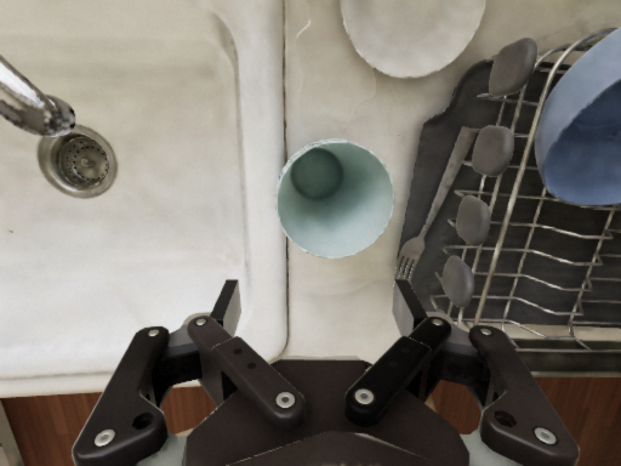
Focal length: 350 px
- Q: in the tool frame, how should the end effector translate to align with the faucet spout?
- Left 6.5 inches, up 4.1 inches.
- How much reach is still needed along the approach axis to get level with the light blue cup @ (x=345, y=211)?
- 5.2 inches.
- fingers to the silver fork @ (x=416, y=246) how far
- 9.1 inches.
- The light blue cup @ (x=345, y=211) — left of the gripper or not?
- No.
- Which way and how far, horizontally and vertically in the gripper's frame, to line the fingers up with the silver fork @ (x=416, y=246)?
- Right 4.7 inches, down 2.2 inches.
